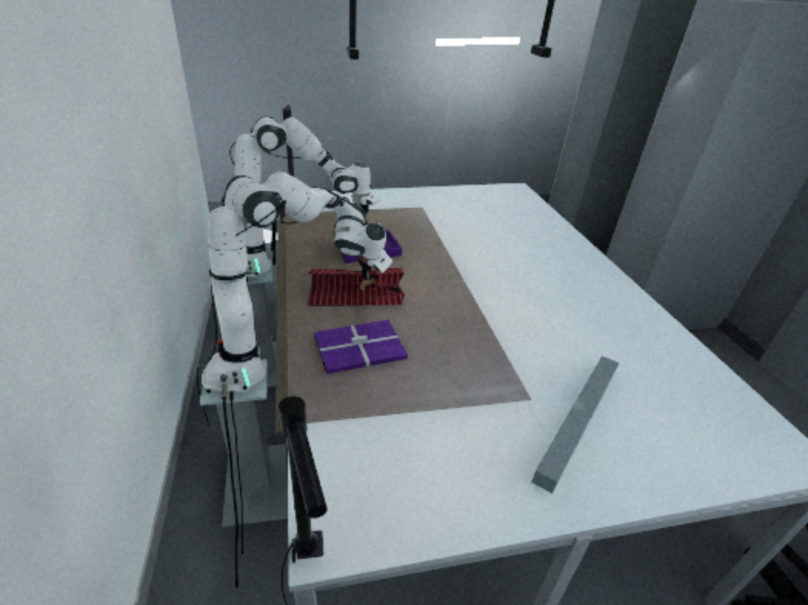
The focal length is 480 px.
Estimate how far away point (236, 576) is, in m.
1.820
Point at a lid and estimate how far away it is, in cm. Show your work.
Position in the image: (374, 340)
Edge pixels: (320, 353), (398, 338)
Apparent span = √((398 - 320)² + (353 - 338)²) = 79 px
True span ≈ 29.6 cm
Distance = focal length · true span / apparent span = 480 · 29.6 / 79 = 179.8 cm
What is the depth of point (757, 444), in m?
1.445
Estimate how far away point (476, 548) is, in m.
1.178
